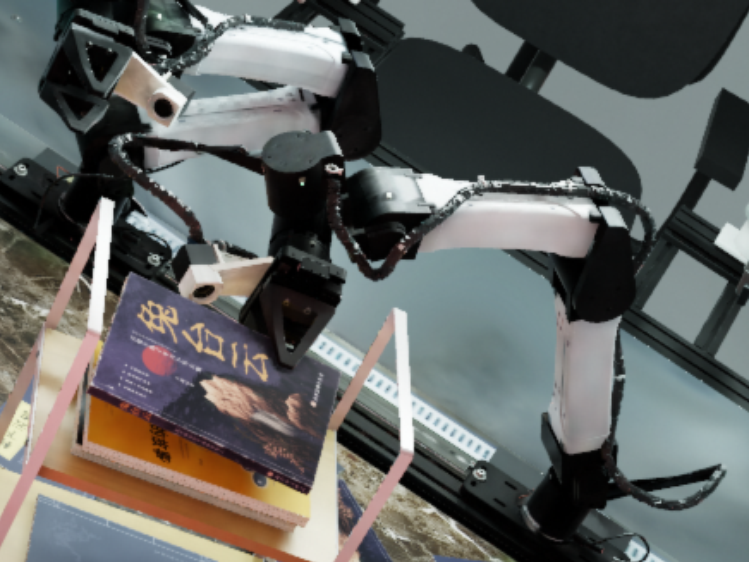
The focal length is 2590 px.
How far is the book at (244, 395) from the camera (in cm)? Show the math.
Real size ≈ 21.1 cm
Edge pixels: (106, 331), (326, 433)
Size in the image = sqrt((326 - 106)^2 + (433 - 331)^2) = 242 px
Distance from the camera = focal length * real size / size in the image = 2590 * 21.1 / 242 = 225.8 cm
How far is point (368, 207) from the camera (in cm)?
239.6
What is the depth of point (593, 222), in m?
2.473
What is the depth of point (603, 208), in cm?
247.8
